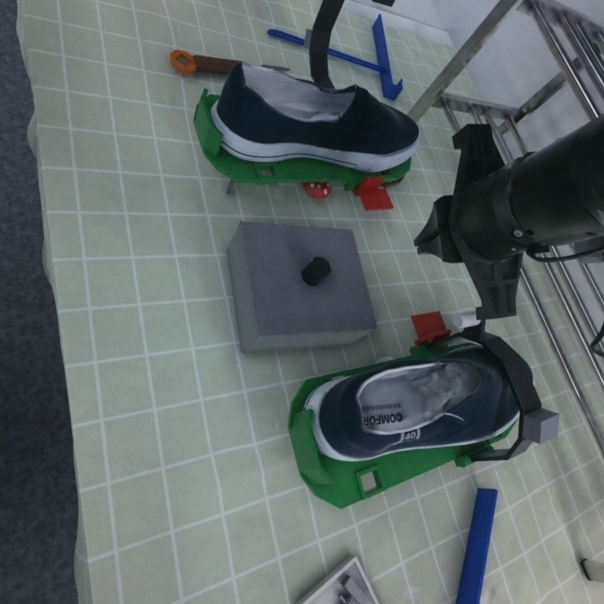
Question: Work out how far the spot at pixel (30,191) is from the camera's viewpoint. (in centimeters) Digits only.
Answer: 110.1

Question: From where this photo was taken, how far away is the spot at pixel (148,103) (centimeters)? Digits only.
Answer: 44.2

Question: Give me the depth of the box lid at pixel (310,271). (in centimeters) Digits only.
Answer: 35.2

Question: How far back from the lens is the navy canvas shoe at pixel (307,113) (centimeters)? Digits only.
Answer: 44.6

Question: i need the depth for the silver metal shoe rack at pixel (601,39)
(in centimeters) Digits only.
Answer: 52.3

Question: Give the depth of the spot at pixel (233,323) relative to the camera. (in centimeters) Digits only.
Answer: 38.4

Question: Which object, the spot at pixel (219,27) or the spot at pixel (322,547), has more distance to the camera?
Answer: spot at pixel (219,27)

